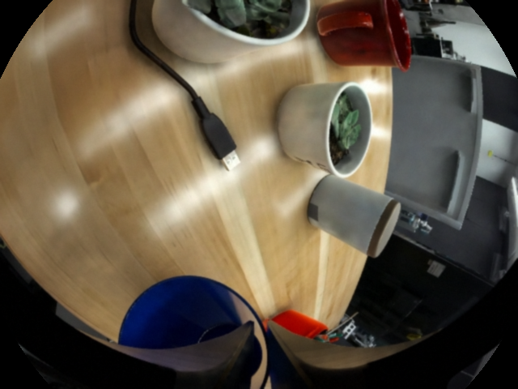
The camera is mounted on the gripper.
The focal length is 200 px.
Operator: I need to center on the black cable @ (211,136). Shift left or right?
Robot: For the black cable @ (211,136), it's left.
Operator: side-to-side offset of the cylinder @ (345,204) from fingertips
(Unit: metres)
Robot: It comes to 0.091 m right.
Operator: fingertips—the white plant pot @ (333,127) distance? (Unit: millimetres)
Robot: approx 142 mm
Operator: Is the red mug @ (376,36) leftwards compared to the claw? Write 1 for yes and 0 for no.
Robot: 0
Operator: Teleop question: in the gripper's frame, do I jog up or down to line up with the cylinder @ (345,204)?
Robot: Move the gripper up.
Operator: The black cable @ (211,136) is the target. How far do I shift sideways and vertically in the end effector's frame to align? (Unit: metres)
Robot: It's 0.031 m left and 0.095 m up in the gripper's frame.
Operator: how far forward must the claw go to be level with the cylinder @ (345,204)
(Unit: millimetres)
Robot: Around 119 mm to go.
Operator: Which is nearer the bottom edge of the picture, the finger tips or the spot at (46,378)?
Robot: The spot at (46,378) is closer to the bottom edge than the finger tips.
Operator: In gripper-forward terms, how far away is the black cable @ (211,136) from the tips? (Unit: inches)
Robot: Something like 2.3 in.
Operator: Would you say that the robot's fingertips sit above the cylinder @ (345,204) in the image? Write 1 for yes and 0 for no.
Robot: 0.
